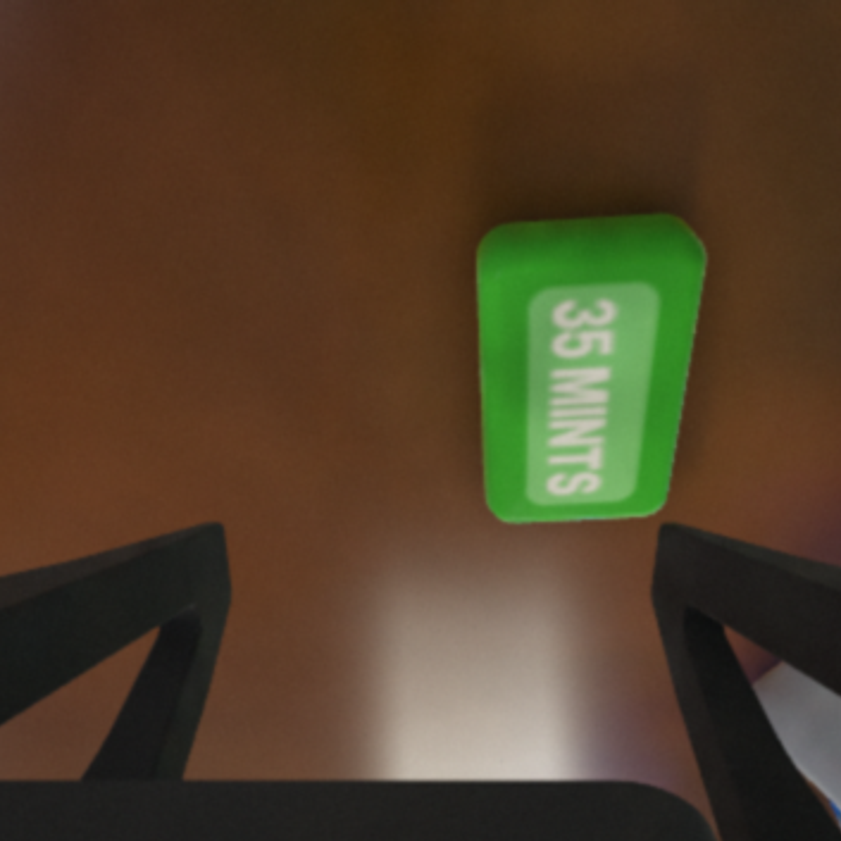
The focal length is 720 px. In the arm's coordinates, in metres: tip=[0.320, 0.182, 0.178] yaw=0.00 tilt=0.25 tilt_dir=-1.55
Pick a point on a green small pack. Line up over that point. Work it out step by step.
Green small pack: pixel (620, 322)
Going straight down, the gripper lands at: (438, 326)
Offset right in the picture ≈ 0.040 m
Offset up in the picture ≈ 0.012 m
Picture right, in the arm's axes = (cos(yaw), sin(yaw)) = (cos(0.00), sin(0.00)) = (1.000, 0.000)
Picture up, in the arm's axes = (-sin(yaw), cos(yaw)) = (0.000, 1.000)
Move = offset right × picture right + offset up × picture up = 0.040 × (1.000, 0.000) + 0.012 × (0.000, 1.000) = (0.040, 0.012) m
Target = tip + move = (0.320, 0.182) + (0.040, 0.012) = (0.360, 0.194) m
Distance to move = √(0.040² + 0.012²) = 0.042 m
Lined up before the move (within 0.02 m)? 0.042 ≥ 0.02, so no
